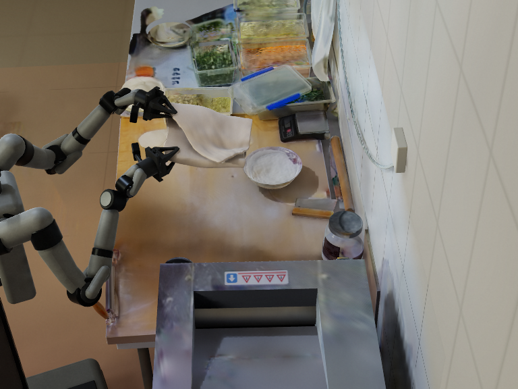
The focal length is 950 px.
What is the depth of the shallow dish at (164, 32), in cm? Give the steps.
Real size: about 20.5 cm
Opposite edges: (147, 34), (192, 34)
Size in the image = 192 - 147 = 45 px
Depth = focal length * real size / size in the image = 950 * 20.5 / 45 = 432.8 cm
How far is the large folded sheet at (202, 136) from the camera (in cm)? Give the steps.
Real size: about 26.5 cm
Opposite edges: (166, 132), (249, 142)
Size in the image = sqrt((249 - 166)^2 + (142 - 132)^2) = 84 px
Depth = focal length * real size / size in the image = 950 * 26.5 / 84 = 299.7 cm
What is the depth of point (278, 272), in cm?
272.2
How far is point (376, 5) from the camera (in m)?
2.832
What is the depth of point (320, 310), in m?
2.611
